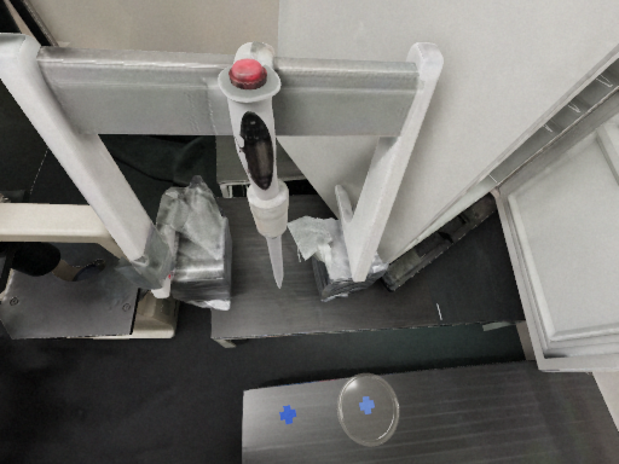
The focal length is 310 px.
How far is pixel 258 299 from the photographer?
0.514 m

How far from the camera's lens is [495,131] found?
0.244 metres

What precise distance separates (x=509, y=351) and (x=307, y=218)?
0.569 meters

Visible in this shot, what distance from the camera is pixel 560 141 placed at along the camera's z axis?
48.2 cm

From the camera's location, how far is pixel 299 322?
0.507 meters

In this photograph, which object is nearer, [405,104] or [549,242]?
[405,104]

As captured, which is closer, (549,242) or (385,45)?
(385,45)

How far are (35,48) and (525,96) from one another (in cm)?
32.2

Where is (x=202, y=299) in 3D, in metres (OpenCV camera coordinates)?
(-0.173, 0.109, 0.495)

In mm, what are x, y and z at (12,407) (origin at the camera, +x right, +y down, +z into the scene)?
(-520, 308, 536)

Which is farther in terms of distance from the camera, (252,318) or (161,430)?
(161,430)

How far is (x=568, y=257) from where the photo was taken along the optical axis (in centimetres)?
45.1

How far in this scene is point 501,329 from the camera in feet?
2.283

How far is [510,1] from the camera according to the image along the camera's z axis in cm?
19.6

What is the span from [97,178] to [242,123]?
0.141 metres

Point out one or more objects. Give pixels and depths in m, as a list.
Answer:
- white pipette (248, 70): 0.177 m
- petri dish (366, 400): 0.465 m

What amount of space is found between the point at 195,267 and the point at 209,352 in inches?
11.19

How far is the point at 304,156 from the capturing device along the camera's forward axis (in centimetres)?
54.6
